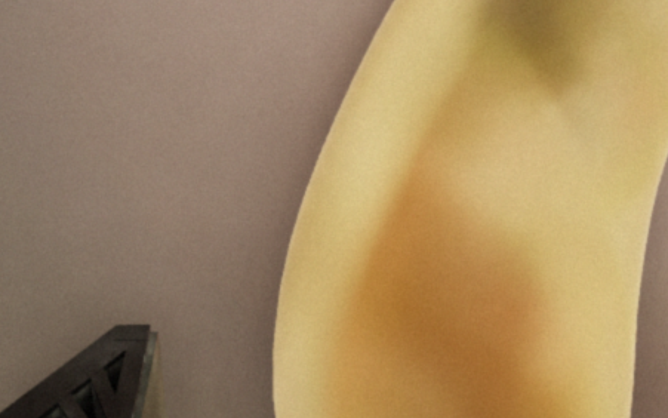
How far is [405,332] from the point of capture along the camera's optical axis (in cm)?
9.6

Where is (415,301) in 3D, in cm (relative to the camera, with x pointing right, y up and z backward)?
(0.6, -0.6, -9.6)

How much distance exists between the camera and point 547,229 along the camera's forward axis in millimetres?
94

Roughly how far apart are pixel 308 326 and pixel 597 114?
0.026 metres

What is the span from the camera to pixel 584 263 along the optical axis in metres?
0.095

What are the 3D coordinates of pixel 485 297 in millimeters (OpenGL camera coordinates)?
(11, -6, -95)

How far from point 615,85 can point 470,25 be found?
1.1 cm

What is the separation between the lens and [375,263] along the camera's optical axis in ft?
0.316

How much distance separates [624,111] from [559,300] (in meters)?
0.014

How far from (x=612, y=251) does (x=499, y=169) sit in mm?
11

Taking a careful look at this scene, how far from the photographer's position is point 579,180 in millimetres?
93

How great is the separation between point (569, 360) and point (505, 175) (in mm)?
15

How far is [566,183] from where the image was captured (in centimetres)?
9.3

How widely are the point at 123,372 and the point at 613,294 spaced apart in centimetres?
3.6

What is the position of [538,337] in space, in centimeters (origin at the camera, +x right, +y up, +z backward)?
(1.4, -0.9, -9.6)

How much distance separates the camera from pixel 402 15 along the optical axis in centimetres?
9.5

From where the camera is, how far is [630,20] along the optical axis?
9.1 cm

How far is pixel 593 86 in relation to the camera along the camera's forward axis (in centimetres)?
9.2
